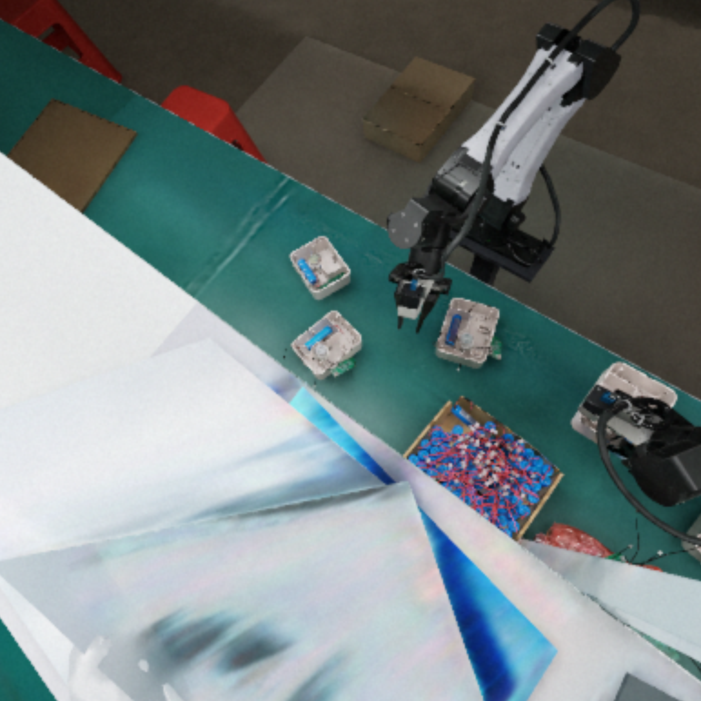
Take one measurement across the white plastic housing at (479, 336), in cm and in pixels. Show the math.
True size ≈ 12.5 cm
Opposite edges: (442, 327), (502, 343)
Size in the image = √((502 - 442)² + (343 - 327)²) = 62 px
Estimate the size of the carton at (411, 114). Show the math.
True size ≈ 42.0 cm
Opposite edges: (386, 146), (449, 69)
Size in the image = √((449 - 386)² + (146 - 69)²) = 99 px
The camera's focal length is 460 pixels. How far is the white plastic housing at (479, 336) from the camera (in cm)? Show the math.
Depth = focal length · true size / size in the image = 460 · 12.5 / 62 = 92.7 cm
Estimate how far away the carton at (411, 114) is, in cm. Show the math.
Depth = focal length · true size / size in the image = 460 · 42.0 / 99 = 195.2 cm
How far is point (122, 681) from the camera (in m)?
0.421
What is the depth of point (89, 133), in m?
1.400
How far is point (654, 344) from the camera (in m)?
1.561
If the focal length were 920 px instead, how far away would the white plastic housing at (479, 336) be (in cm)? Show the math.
Depth = focal length · true size / size in the image = 920 · 12.5 / 62 = 185.5 cm
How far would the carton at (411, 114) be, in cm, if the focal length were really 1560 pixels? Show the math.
Depth = focal length · true size / size in the image = 1560 · 42.0 / 99 = 661.8 cm
